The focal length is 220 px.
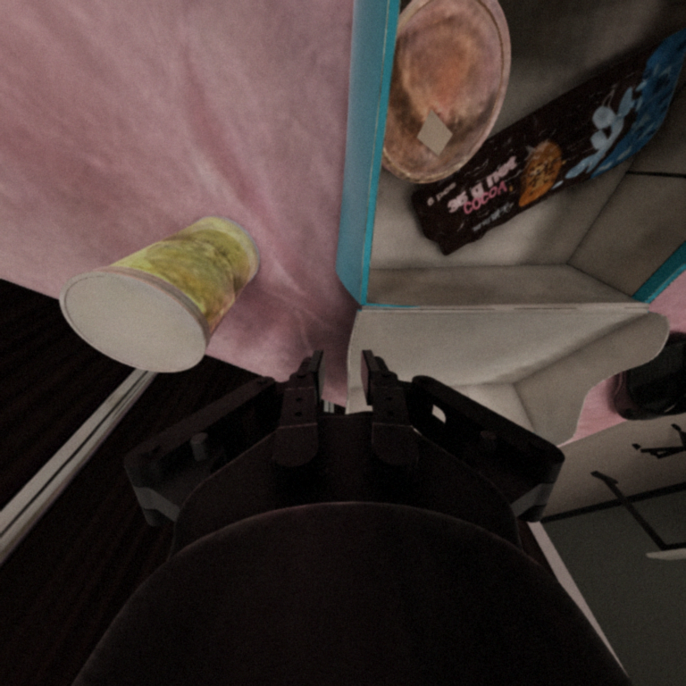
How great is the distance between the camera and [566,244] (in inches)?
10.47

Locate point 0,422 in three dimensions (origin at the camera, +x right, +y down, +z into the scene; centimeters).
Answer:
(-54.7, 12.8, 35.8)

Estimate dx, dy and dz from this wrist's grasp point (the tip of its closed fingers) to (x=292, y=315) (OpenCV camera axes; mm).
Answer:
(-72, -55, 166)

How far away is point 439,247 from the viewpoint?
10.32 inches

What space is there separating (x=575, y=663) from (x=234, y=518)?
5.6 cm

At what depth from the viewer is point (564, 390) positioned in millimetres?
294

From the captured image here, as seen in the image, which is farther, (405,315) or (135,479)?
(405,315)

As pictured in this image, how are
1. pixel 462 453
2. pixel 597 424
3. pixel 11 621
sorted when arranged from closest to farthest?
pixel 462 453
pixel 11 621
pixel 597 424

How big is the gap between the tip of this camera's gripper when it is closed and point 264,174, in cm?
20.3

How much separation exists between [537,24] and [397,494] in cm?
31.7

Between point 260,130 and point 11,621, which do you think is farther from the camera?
point 11,621

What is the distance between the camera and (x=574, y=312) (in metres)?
0.209

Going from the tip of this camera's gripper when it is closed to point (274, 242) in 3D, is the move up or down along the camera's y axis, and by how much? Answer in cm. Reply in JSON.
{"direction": "up", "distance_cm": 13.1}

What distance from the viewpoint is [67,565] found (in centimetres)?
32.6

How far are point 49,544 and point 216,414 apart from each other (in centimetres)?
54.4

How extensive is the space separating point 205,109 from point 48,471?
591 mm

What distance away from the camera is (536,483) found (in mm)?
66

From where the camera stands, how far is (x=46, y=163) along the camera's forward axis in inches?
8.10

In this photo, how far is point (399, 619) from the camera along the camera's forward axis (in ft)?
0.061

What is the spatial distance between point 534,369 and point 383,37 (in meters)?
0.386

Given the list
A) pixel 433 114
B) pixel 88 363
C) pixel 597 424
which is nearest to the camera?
pixel 433 114

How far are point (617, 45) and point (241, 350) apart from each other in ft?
1.578

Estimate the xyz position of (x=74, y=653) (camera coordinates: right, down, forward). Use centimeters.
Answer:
(-34.8, 40.3, 29.1)

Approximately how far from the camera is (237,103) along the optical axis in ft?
0.608

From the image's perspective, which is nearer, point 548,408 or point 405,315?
point 405,315

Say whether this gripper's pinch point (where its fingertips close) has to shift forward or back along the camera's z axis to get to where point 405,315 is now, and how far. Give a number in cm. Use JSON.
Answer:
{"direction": "forward", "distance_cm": 5.5}

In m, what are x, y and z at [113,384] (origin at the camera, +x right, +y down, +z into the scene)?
(-0.496, 0.090, 0.485)
